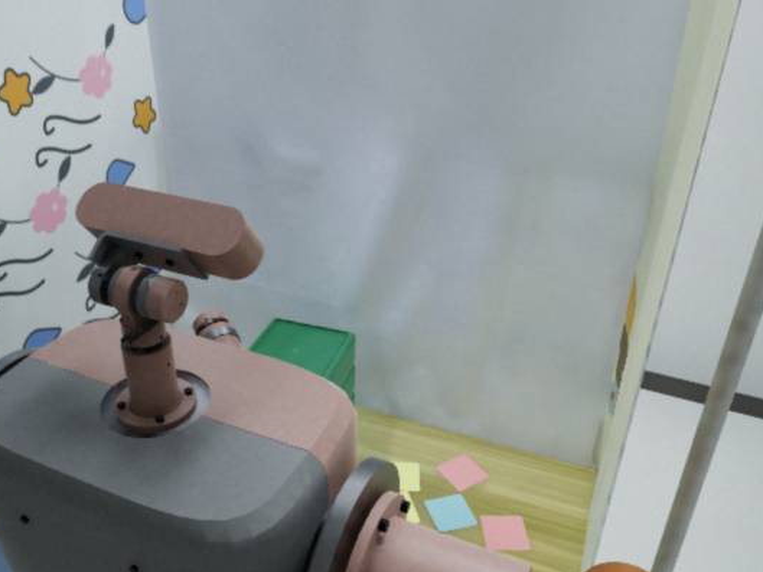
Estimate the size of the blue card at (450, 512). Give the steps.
Actual size ≈ 7.6 cm
Edge pixels: (431, 516), (470, 509)
Size in the image = √((470 − 431)² + (516 − 509)²) = 40 px
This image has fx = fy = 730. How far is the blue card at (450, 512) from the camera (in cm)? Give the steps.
Depth = focal length × actual size / size in the image = 730 × 7.6 / 40 = 138.7 cm
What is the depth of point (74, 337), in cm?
69.9
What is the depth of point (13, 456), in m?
0.564
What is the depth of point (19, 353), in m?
0.712
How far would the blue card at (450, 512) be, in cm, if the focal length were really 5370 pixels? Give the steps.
Depth = focal length × actual size / size in the image = 5370 × 7.6 / 40 = 1020.3 cm
